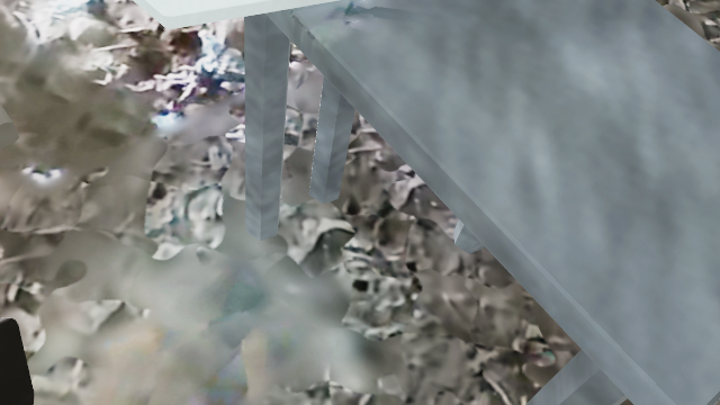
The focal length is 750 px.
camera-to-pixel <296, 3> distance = 53.5cm
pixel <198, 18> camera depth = 51.3cm
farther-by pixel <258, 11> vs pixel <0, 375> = 43.5cm
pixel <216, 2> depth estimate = 51.6cm
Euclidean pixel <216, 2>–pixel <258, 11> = 3.0cm
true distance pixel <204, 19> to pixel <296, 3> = 6.7cm
